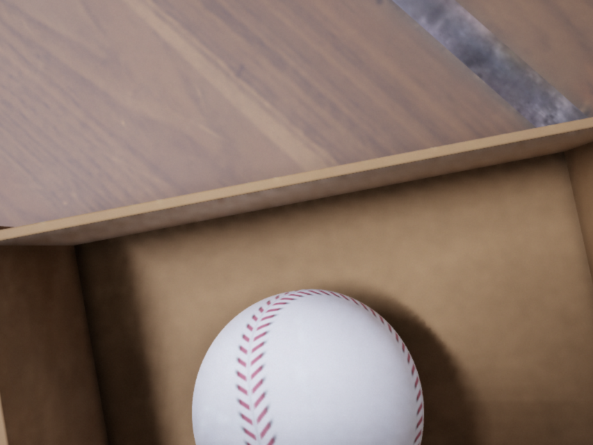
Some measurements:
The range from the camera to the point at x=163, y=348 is 19.9 cm.
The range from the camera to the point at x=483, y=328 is 20.0 cm.
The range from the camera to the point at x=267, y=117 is 20.6 cm.
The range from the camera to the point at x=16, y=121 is 20.5 cm.
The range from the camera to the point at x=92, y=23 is 20.7 cm.
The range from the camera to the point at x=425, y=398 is 19.9 cm.
